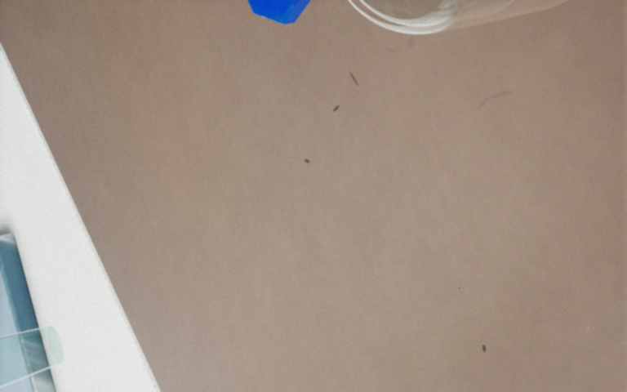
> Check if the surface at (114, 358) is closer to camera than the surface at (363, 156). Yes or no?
No.
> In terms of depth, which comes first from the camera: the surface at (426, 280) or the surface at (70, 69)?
The surface at (426, 280).
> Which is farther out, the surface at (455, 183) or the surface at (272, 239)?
The surface at (272, 239).
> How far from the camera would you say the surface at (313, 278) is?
510 millimetres.
